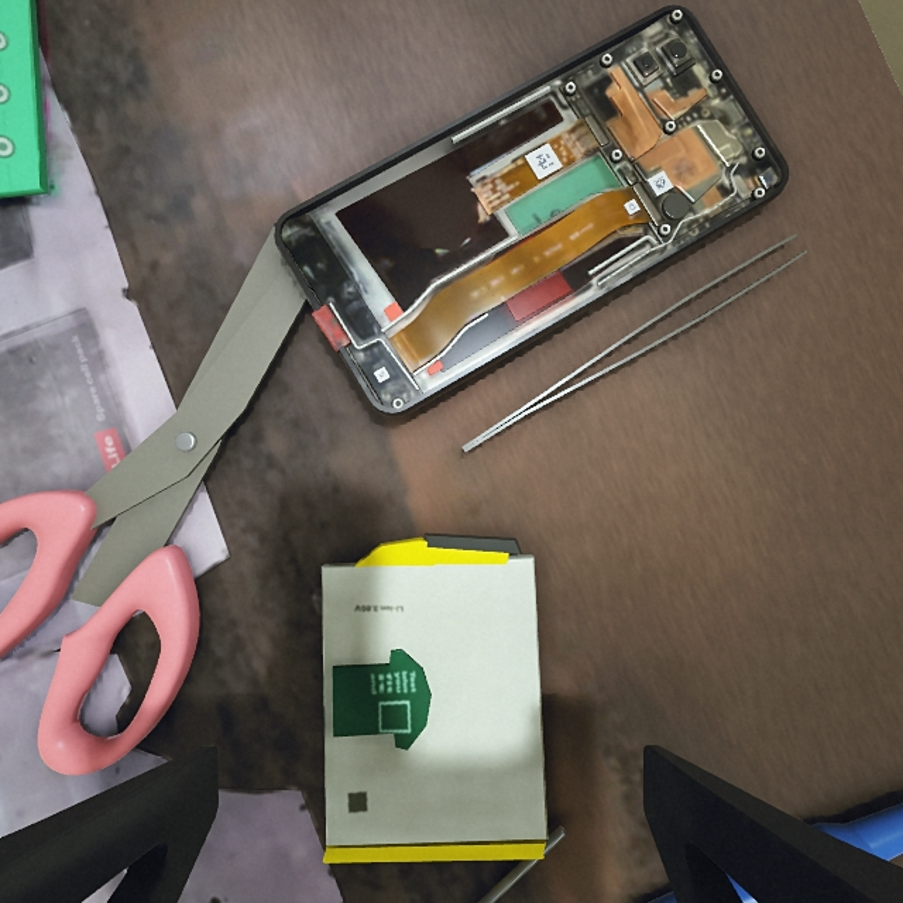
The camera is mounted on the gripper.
To line the gripper up with the disassembled black smartphone, it needs to move 0.025 m to the right.
Measured from the fingertips, the pink scissors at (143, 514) are 0.119 m away.
Laterally, the surface at (105, 54) lies away from the gripper tips by 0.118 m to the left.
